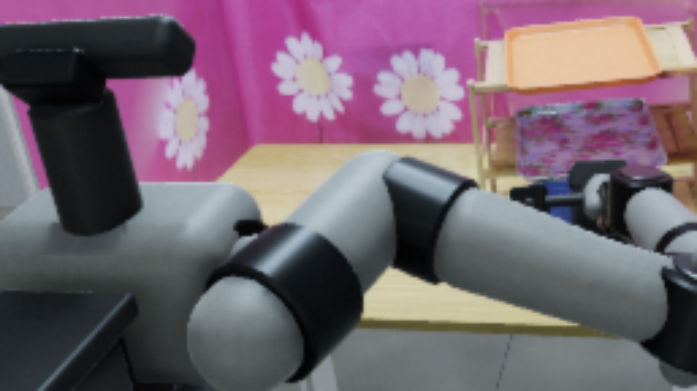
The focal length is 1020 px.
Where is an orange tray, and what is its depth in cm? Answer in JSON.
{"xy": [530, 69], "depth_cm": 154.7}
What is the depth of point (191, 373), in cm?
73.9
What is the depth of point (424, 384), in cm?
259.5
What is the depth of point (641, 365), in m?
2.556
